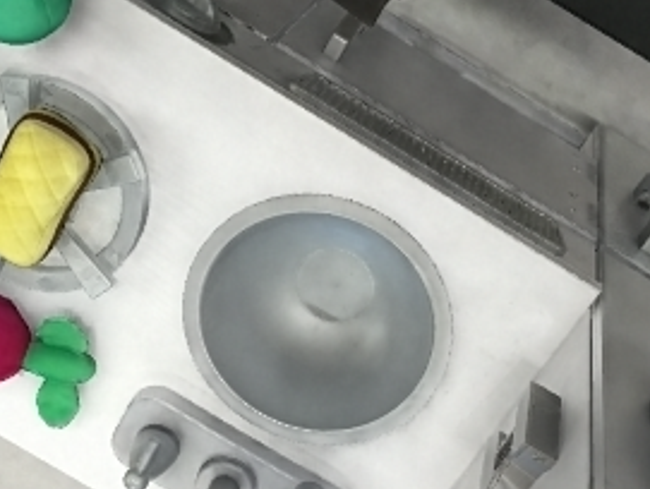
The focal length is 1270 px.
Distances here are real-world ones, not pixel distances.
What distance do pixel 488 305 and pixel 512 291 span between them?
17 mm

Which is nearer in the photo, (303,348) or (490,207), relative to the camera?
(490,207)

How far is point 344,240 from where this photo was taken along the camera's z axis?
0.802 m

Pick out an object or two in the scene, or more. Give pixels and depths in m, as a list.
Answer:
- sink basin (313, 336): 0.827 m
- yellow plushy (41, 145): 0.685 m

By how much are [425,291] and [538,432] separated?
0.140m

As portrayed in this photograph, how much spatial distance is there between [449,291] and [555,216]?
0.111m

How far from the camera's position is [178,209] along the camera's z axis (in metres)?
0.753

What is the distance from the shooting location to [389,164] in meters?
0.718

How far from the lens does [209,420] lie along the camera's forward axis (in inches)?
31.13

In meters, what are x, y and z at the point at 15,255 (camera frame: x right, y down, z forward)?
(-0.173, 0.006, 0.712)

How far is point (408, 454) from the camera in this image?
0.781 metres

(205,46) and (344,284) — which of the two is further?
(344,284)

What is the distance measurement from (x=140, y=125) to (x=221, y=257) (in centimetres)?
9.3

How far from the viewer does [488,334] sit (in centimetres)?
74.3

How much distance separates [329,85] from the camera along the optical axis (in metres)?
0.779

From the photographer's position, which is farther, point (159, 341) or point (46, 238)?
point (159, 341)

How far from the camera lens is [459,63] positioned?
107.2cm

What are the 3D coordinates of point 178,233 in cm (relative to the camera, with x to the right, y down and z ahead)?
(-8.7, -0.6, 75.8)
